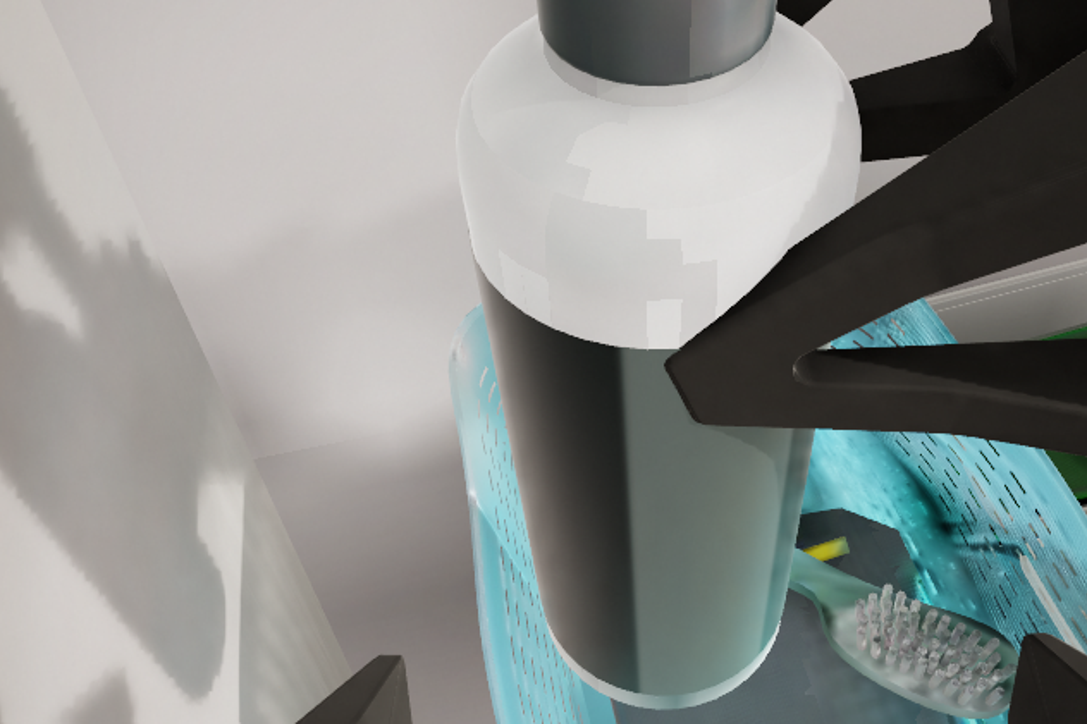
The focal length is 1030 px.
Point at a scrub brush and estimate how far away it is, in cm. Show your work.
Location: (934, 671)
Opposite edges: (879, 684), (913, 600)
Span in the image = sqrt((913 - 879)^2 + (684 - 600)^2) = 91 px
Real span: about 3.2 cm
Distance from the camera = focal length * real span / span in the image = 1030 * 3.2 / 91 = 36.2 cm
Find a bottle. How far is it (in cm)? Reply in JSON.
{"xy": [697, 566], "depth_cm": 16.0}
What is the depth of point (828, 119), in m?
0.117
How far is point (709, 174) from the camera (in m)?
0.109
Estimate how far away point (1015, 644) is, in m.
0.381
